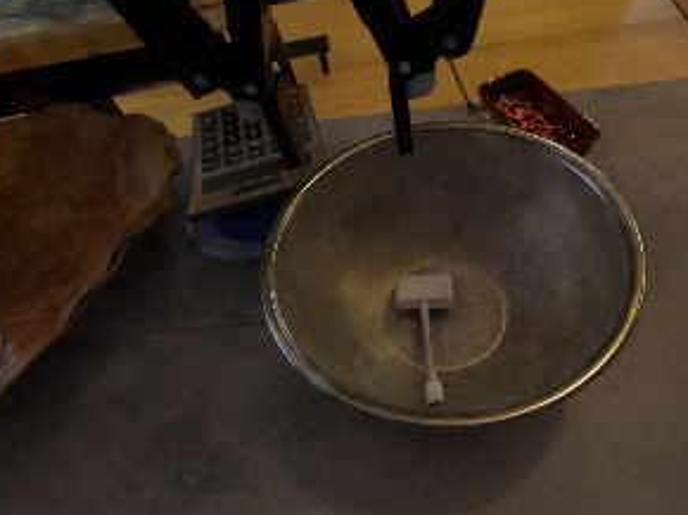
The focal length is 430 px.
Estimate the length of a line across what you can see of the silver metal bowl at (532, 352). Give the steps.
True span: about 19.3 cm
Opposite edges: (261, 276), (647, 276)
Apparent span = 647 - 261 = 386 px
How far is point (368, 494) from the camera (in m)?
0.241
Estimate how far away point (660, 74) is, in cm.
154.7
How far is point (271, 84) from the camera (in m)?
0.180
